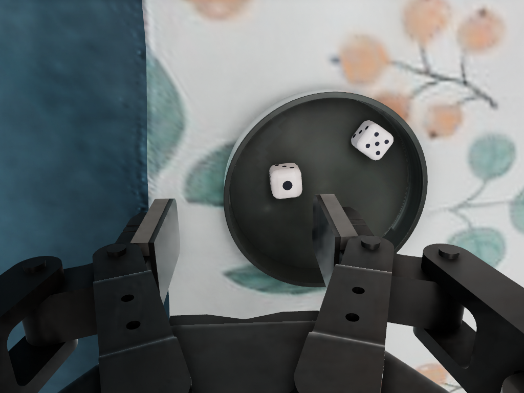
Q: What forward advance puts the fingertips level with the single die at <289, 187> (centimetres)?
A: 1.9
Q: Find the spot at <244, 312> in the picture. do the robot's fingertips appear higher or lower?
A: Higher.
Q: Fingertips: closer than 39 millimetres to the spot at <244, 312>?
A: No.
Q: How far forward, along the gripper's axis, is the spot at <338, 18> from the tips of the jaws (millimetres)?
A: 37
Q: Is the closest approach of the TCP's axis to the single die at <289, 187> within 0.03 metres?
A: Yes.
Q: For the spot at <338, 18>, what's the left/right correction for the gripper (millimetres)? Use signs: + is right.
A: 36
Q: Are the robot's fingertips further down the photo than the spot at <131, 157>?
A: Yes.
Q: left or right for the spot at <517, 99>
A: right
